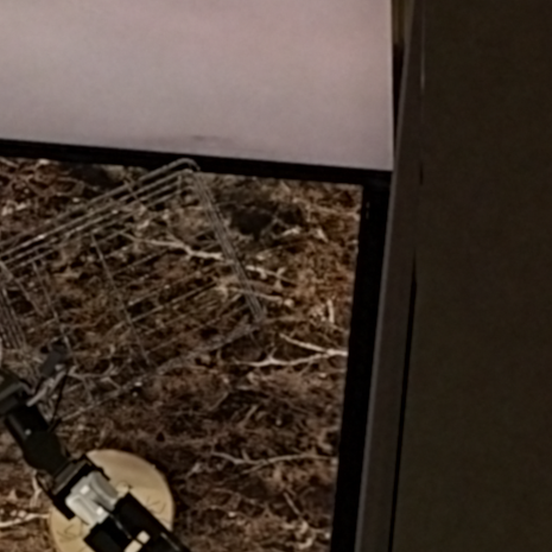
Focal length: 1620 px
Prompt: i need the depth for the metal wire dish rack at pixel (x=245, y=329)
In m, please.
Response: 2.60 meters.

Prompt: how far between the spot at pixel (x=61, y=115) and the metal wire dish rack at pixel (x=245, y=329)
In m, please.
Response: 0.49 meters.

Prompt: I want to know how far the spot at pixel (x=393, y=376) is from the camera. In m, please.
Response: 2.23 meters.

